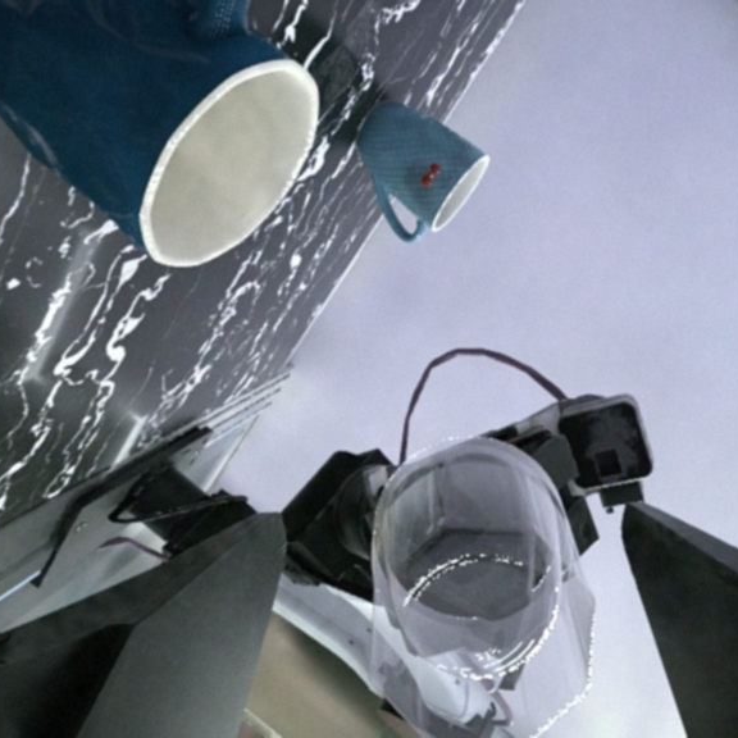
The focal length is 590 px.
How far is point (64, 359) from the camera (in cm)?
38.6
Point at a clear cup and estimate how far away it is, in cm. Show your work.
Location: (484, 625)
Edge pixels: (374, 585), (591, 590)
Apparent size = sqrt((591 - 374)^2 + (590 - 585)^2) = 217 px
Physical size ≈ 4.4 cm
Distance from the camera = focal length * physical size / apparent size = 590 * 4.4 / 217 = 12.0 cm
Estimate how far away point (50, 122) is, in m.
0.178
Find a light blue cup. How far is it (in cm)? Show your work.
Location: (423, 151)
Edge pixels: (356, 137), (460, 207)
Apparent size = sqrt((460 - 356)^2 + (207 - 137)^2) = 125 px
Physical size ≈ 11.8 cm
Distance from the camera = focal length * physical size / apparent size = 590 * 11.8 / 125 = 55.7 cm
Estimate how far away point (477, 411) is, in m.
0.883
